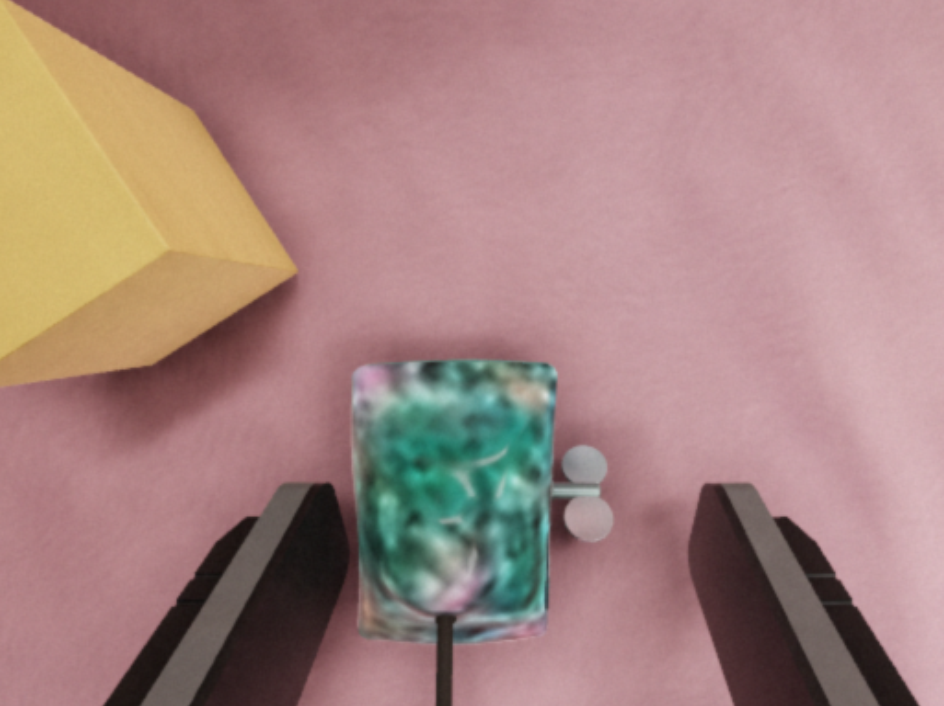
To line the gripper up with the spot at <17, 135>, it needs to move two inches to the left.
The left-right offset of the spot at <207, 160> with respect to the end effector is two inches to the left.
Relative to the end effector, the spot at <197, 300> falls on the left.
